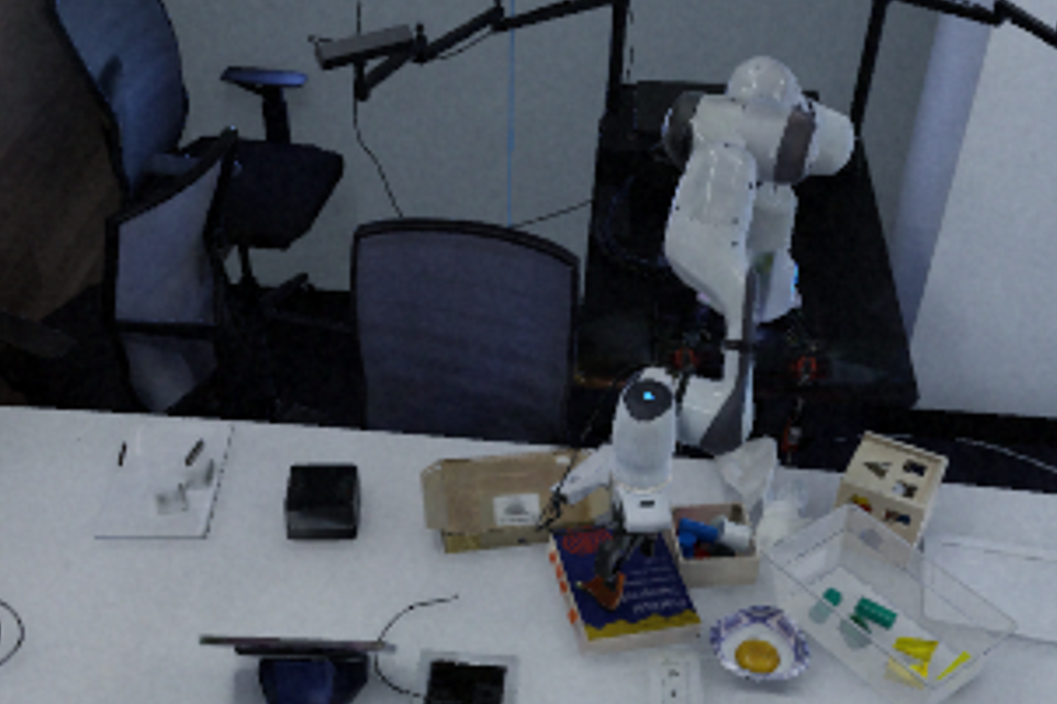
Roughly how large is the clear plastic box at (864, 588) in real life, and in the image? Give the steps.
Physical size ~ 33.6 cm
Edge pixels: (796, 532), (972, 678)
Size in pixels = sqrt((972 - 796)**2 + (678 - 532)**2) = 229 px
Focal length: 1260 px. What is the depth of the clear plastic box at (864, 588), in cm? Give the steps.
Distance from the camera = focal length * physical size / size in pixels = 1260 * 33.6 / 229 = 184.9 cm
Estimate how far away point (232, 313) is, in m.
3.098
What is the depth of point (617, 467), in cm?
175.8
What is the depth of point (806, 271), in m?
2.461
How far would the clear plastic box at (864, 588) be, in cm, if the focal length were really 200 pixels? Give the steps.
Distance from the camera = focal length * physical size / size in pixels = 200 * 33.6 / 229 = 29.3 cm
